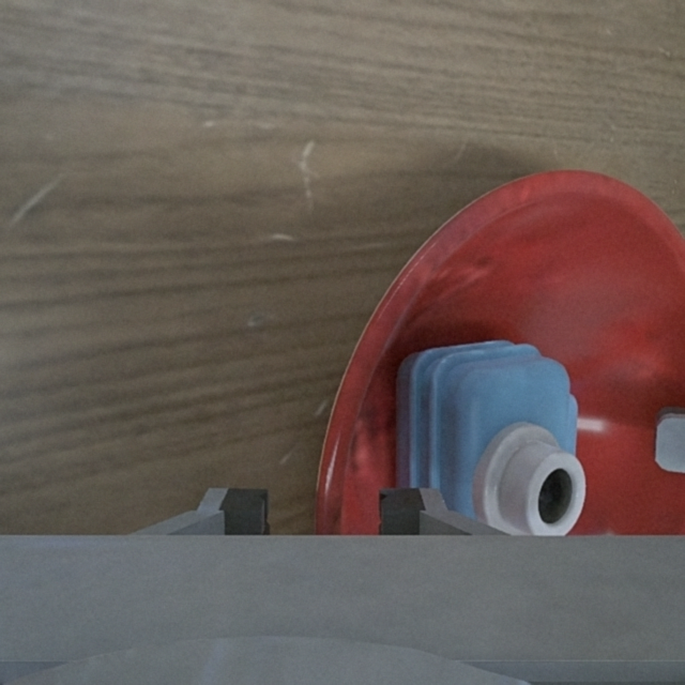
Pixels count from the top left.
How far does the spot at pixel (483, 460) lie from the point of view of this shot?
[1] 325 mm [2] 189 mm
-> [2]
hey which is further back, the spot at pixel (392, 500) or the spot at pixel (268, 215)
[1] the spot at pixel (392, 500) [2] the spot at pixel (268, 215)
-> [2]
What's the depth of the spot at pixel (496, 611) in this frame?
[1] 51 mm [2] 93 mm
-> [2]
